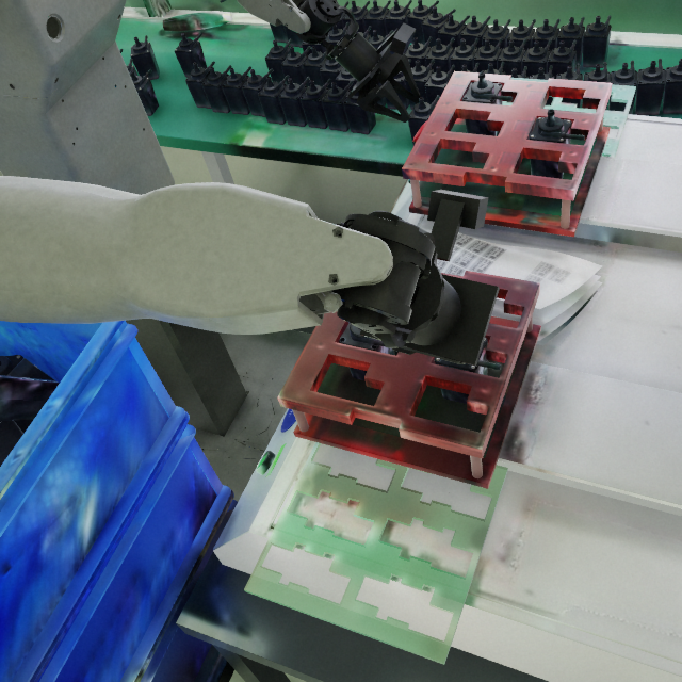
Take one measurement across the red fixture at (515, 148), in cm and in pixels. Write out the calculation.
True size ≈ 22.7 cm
Opposite edges: (420, 134), (599, 161)
Size in the image = √((599 - 420)² + (161 - 134)²) = 181 px
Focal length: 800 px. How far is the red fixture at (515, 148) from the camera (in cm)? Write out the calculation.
Depth = focal length × true size / size in the image = 800 × 22.7 / 181 = 100.3 cm
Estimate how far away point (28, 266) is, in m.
0.532
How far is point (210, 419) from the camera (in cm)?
166.7
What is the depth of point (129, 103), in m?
1.198
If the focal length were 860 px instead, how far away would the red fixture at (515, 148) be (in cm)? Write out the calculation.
Depth = focal length × true size / size in the image = 860 × 22.7 / 181 = 107.9 cm
